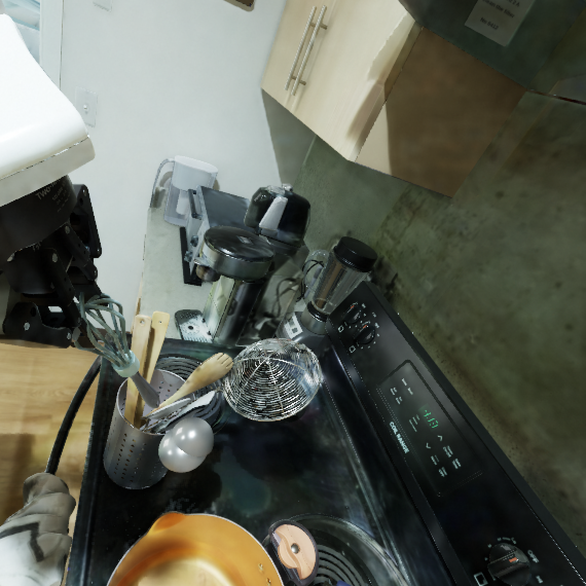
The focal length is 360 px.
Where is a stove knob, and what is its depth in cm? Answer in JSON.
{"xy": [515, 574], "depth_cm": 49.4}
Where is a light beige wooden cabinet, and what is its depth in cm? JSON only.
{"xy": [349, 36], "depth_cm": 80.1}
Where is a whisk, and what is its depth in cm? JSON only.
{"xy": [122, 363], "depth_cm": 36.4}
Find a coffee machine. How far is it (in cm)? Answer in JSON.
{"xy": [254, 306], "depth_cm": 98.9}
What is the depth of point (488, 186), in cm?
76.0
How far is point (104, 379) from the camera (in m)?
0.761
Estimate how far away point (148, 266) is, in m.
1.230
